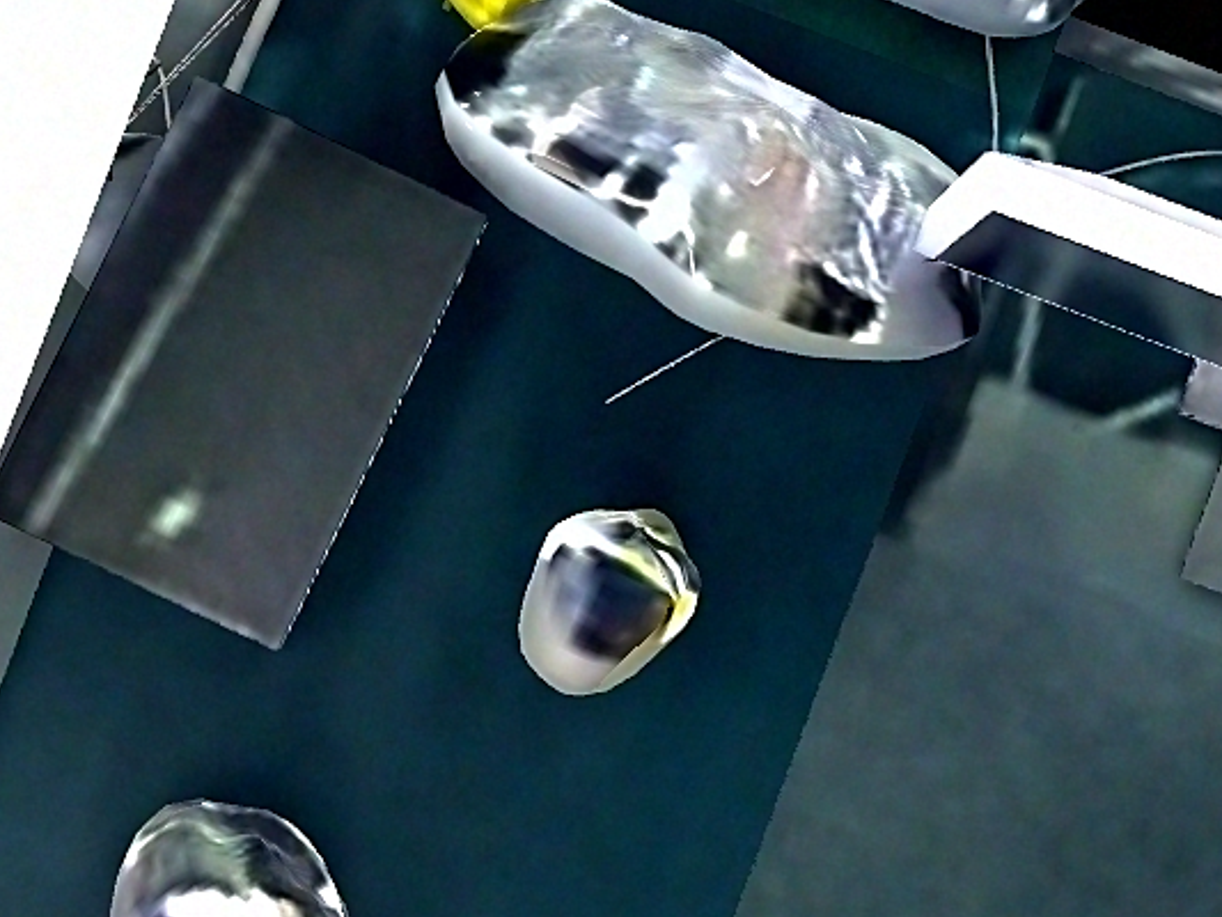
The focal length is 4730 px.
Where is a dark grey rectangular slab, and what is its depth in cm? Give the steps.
Pixel: (214, 482)
Opposite edges: (113, 575), (325, 137)
Size in pixels = √((325 - 113)² + (575 - 137)²) = 487 px
Physical size ≈ 23.8 cm
Depth = focal length × physical size / size in pixels = 4730 × 23.8 / 487 = 231.2 cm
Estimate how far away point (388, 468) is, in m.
2.502
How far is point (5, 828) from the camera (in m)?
2.473
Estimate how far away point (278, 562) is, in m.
2.316
